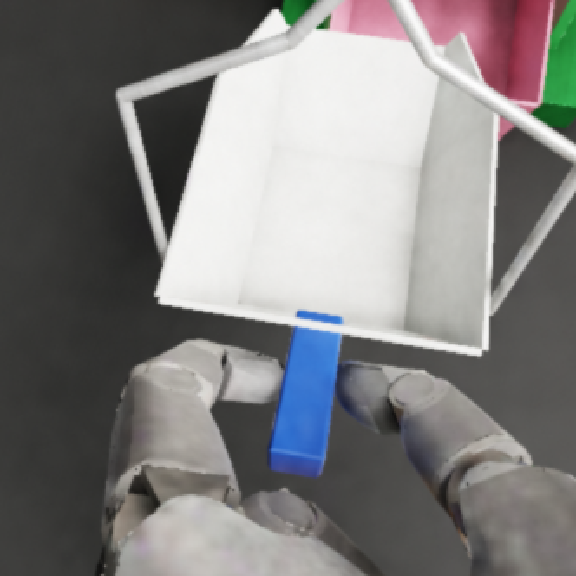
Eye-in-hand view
Check whether the spot at (125, 203) lies at a greater depth than the scoop @ (375, 163).
yes
Let me know the depth of the spot at (339, 129). Use m. Reply in plain English.
About 0.212 m.
What depth would a depth sensor at the camera report for the spot at (474, 104), in m? Reply in plain English.
0.186 m.
How far does the spot at (314, 117) lie from the point of view of this shot, in m? Reply in plain English.
The camera is 0.212 m from the spot at (314, 117).
Determine the distance from the scoop @ (375, 163) to the spot at (72, 125). Use m. Reply in plain English.
Roughly 0.243 m.
How far back from the lens is the spot at (205, 415), in m? Reply in plain English.
Depth: 0.100 m.
Which sits in front relative to the camera, the spot at (535, 412) or the spot at (72, 125)? Reply in plain English.
The closer one is the spot at (535, 412).
